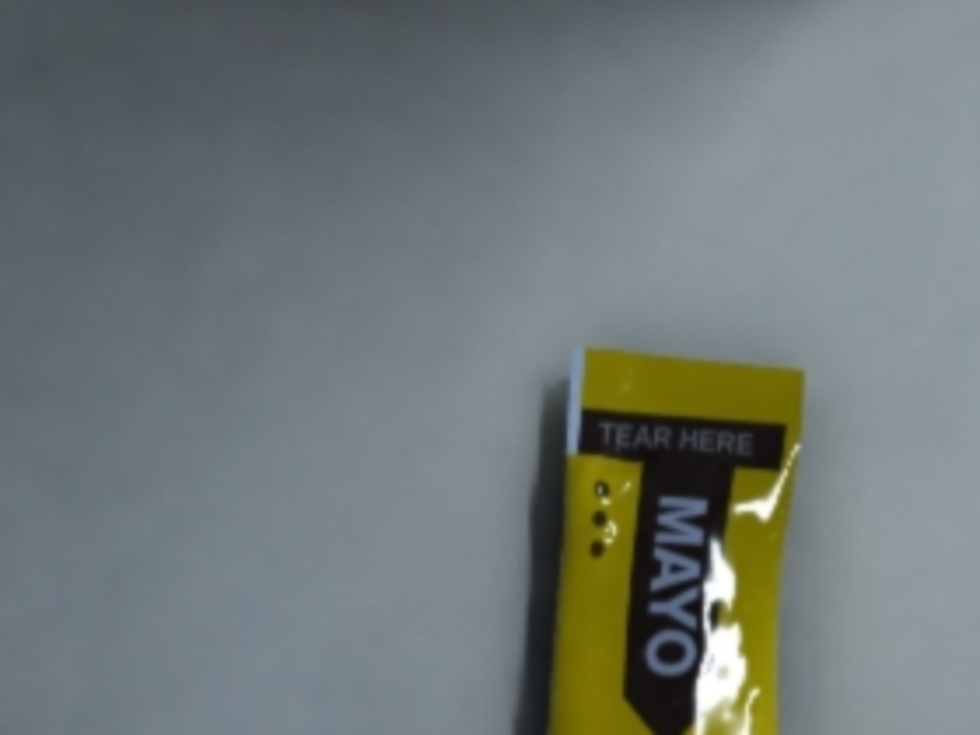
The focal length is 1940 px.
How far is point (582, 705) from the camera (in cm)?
22.3
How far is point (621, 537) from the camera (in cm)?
23.3
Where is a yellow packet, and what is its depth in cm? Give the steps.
Location: (712, 470)
Opposite edges: (549, 683), (776, 691)
Size in pixels = sqrt((776 - 549)^2 + (691 - 683)^2) = 227 px
Actual size: about 2.7 cm
Distance from the camera = focal length * actual size / size in pixels = 1940 * 2.7 / 227 = 23.1 cm
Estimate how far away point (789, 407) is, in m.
0.246
